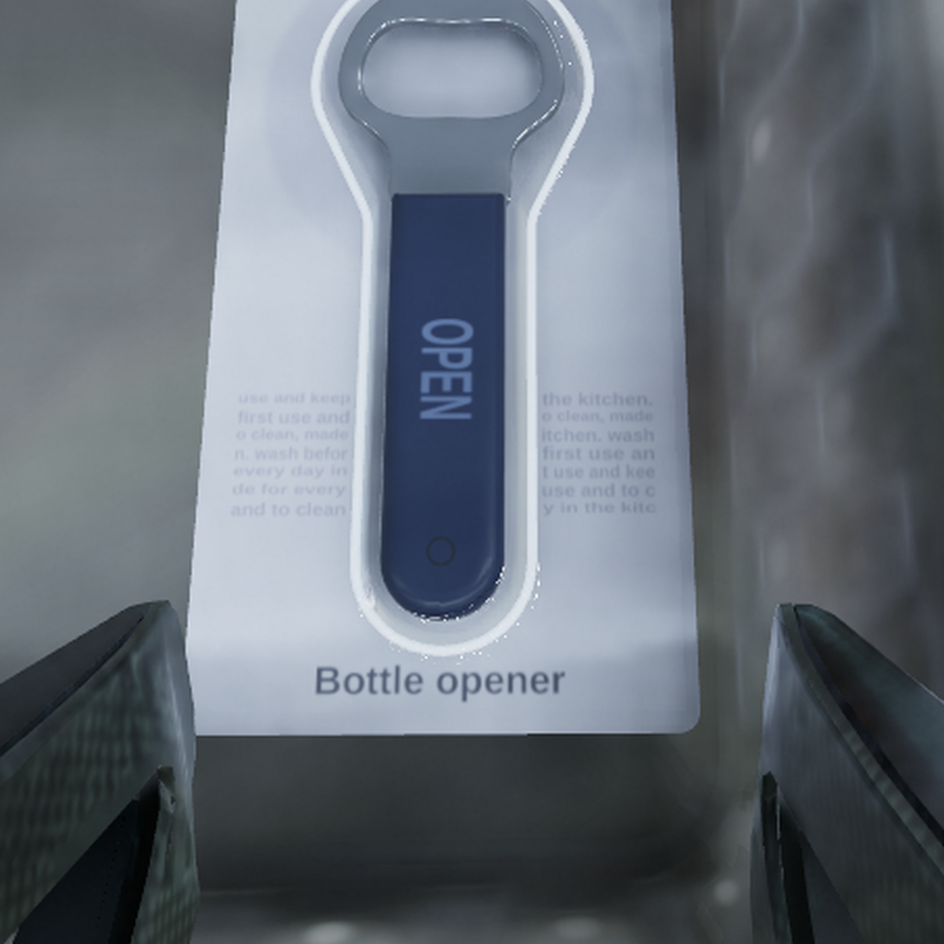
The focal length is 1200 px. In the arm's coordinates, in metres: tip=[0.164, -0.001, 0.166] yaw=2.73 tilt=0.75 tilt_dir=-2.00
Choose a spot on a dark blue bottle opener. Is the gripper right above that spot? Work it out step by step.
Dark blue bottle opener: at (472, 476)
Going straight down, the gripper lands at: (490, 697)
Gap right in the image ≈ -0.003 m
Gap up in the image ≈ 0.029 m
Image right, in the arm's axes = (cos(yaw), sin(yaw)) = (cos(2.73), sin(2.73)) = (-0.916, 0.400)
Image up, in the arm's axes = (-sin(yaw), cos(yaw)) = (-0.400, -0.916)
Move = gap right · image right + gap up · image up = -0.003 · (-0.916, 0.400) + 0.029 · (-0.400, -0.916) = (-0.009, -0.028) m
New position = tip + move = (0.164, -0.001) + (-0.009, -0.028) = (0.155, -0.029) m
Length of the move = √((-0.009)² + (-0.028)²) = 0.029 m
Lined up (within 0.02 m)? 0.029 ≥ 0.02, so no
